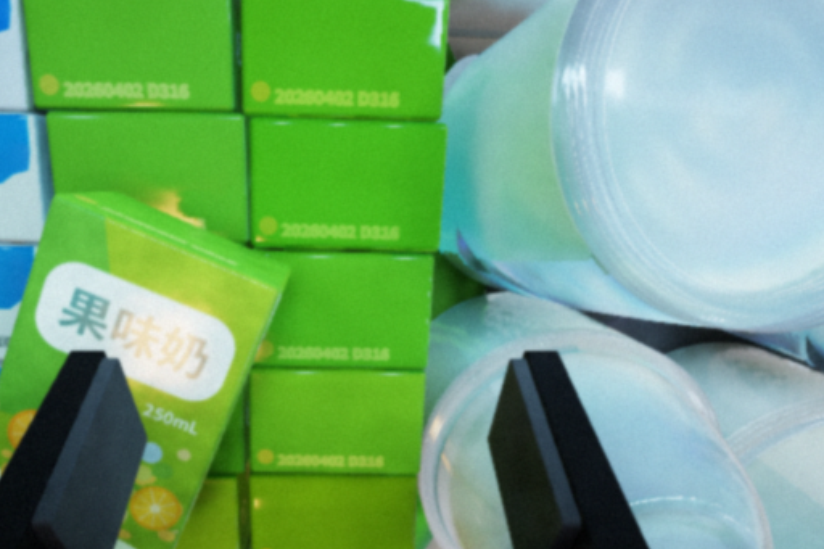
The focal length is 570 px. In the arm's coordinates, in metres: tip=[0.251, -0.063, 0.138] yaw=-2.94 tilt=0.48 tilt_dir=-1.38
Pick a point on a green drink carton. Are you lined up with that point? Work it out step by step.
Green drink carton: pixel (364, 194)
Where the gripper would land: (324, 315)
Offset right in the image ~ 0.014 m
Offset up in the image ~ 0.041 m
Image right, in the arm's axes = (cos(yaw), sin(yaw)) = (cos(-2.94), sin(-2.94)) = (-0.980, -0.200)
Image up, in the arm's axes = (-sin(yaw), cos(yaw)) = (0.200, -0.980)
Move = offset right * image right + offset up * image up = 0.014 * (-0.980, -0.200) + 0.041 * (0.200, -0.980) = (-0.006, -0.043) m
Target = tip + move = (0.251, -0.063) + (-0.006, -0.043) = (0.245, -0.106) m
Distance to move = sqrt((-0.006)**2 + (-0.043)**2) = 0.043 m
Lined up (within 0.02 m)? 0.043 >= 0.02, so no
